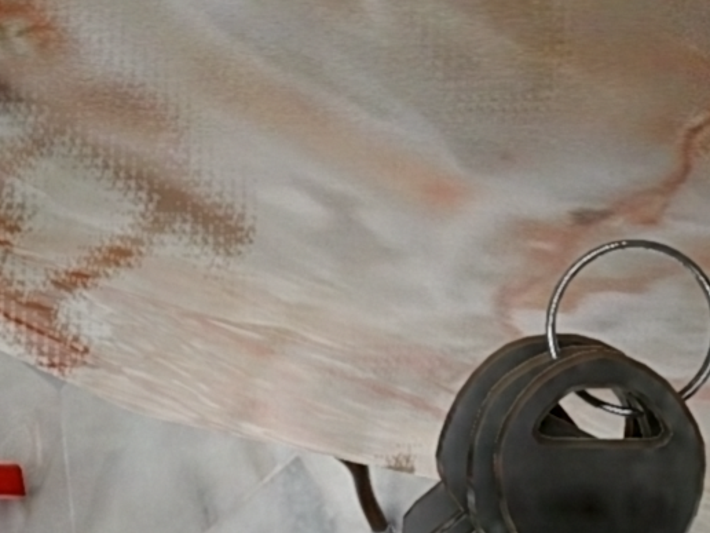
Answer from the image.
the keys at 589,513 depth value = 88 mm
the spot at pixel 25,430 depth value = 1360 mm
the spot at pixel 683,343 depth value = 301 mm
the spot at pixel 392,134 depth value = 232 mm
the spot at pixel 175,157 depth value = 294 mm
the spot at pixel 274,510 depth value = 1122 mm
